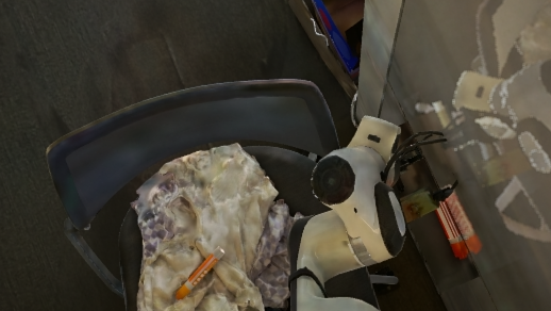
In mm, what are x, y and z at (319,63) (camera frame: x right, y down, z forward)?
(128, -266, 2592)

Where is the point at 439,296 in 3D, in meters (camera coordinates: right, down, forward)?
(0.453, 0.388, 2.476)

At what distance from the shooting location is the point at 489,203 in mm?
1227

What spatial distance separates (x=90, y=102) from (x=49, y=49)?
207mm

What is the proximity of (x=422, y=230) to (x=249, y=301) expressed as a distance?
13.91 inches

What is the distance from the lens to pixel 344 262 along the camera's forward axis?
4.368 feet

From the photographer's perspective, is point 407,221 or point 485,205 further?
point 407,221

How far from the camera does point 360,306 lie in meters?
1.15

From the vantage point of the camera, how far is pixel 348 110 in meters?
2.57

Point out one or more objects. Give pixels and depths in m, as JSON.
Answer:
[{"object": "orange marker", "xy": [202, 272], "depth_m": 1.710}, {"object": "cream cloth", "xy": [241, 201], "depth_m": 1.767}, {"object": "gray chair", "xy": [148, 134], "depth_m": 1.494}, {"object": "red marker", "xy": [449, 231], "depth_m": 1.602}]

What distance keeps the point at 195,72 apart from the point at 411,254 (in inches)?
31.74

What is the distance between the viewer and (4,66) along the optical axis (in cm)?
266.0

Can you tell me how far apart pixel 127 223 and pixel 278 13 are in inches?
40.41

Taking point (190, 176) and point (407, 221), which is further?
point (190, 176)

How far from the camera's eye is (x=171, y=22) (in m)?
2.64

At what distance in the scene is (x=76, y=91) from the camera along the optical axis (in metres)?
2.63

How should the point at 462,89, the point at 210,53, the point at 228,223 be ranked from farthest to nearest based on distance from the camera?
the point at 210,53 > the point at 228,223 > the point at 462,89

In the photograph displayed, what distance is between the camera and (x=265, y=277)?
1.75 m
